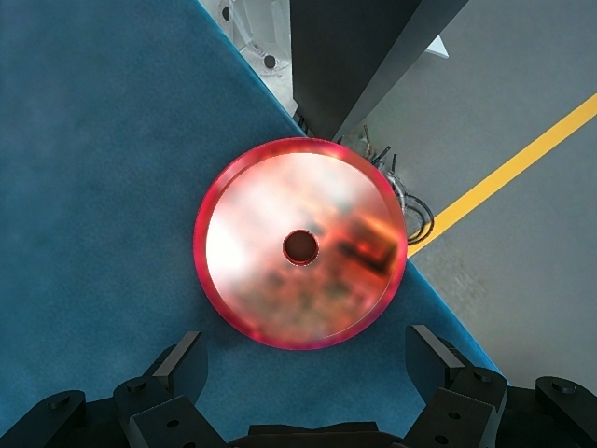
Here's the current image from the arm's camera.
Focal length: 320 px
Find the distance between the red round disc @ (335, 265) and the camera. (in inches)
Maybe 5.8 in.
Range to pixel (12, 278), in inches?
I'd say 6.0 in.
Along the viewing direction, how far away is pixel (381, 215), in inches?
Pixel (381, 215) sits about 5.7 in away.
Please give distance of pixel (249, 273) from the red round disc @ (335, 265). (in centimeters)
Straight line: 3.9 cm.
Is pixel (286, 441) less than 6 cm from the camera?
Nope.
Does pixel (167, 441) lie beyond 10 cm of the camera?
Nope.
